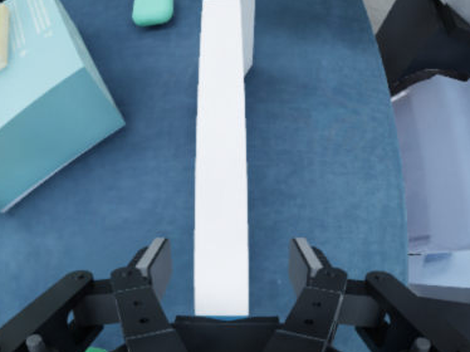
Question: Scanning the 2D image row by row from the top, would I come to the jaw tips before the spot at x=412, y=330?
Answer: yep

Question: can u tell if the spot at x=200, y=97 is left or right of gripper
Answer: left

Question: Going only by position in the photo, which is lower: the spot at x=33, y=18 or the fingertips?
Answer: the fingertips

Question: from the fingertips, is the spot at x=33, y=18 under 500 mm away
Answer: yep

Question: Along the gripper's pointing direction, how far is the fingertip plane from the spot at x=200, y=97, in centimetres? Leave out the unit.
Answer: 2

